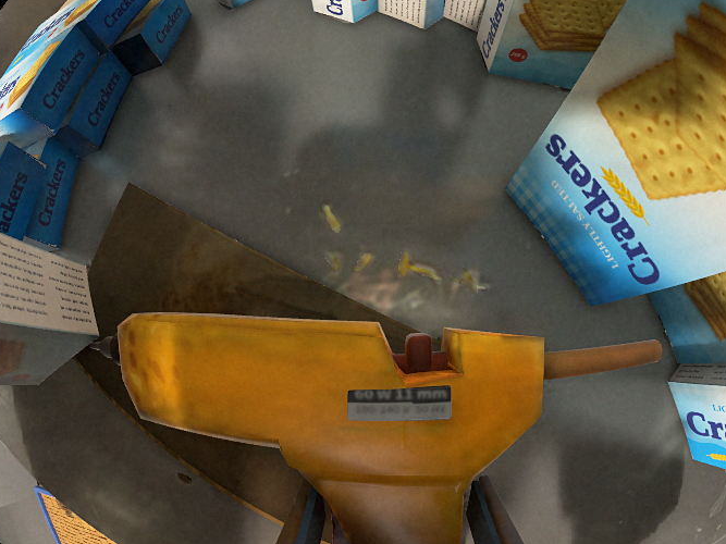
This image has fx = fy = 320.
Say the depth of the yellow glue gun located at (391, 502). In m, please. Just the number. 0.083
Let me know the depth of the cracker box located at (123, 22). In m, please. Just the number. 0.218
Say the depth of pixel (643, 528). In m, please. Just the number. 0.144
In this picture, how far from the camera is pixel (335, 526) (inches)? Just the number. 3.5
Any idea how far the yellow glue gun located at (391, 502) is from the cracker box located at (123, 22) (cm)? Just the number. 48.1
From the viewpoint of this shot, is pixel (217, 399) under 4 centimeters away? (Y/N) N
